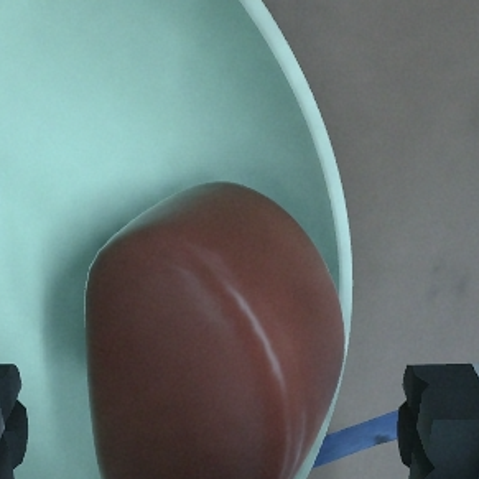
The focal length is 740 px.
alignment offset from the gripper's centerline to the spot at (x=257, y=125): Right by 0.01 m; up by 0.04 m
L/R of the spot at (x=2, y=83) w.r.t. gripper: Left
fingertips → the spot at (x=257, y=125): 0.05 m
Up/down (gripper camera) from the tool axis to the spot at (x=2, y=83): Up
